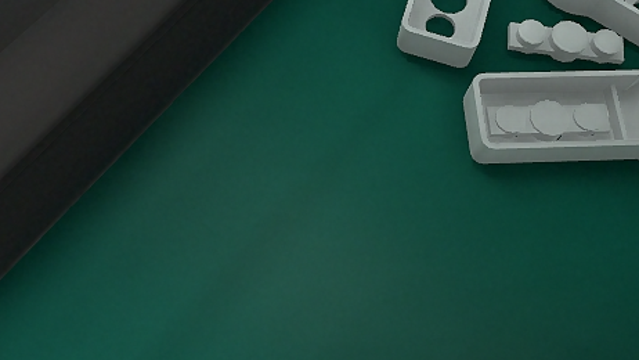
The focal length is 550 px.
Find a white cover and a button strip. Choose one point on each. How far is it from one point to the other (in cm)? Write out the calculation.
White cover: pixel (534, 112), depth ~ 11.7 cm
Button strip: pixel (555, 45), depth ~ 12.3 cm
Gap in the image plane ~ 1.7 cm
Depth gap = 12.3 - 11.7 = 0.6 cm
Total distance = sqrt(gap in the image plane**2 + depth gap**2) = sqrt(1.7**2 + 0.6**2) = 1.8 cm
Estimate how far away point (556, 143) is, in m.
0.11
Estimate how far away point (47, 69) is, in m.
0.10
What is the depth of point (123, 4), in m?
0.10
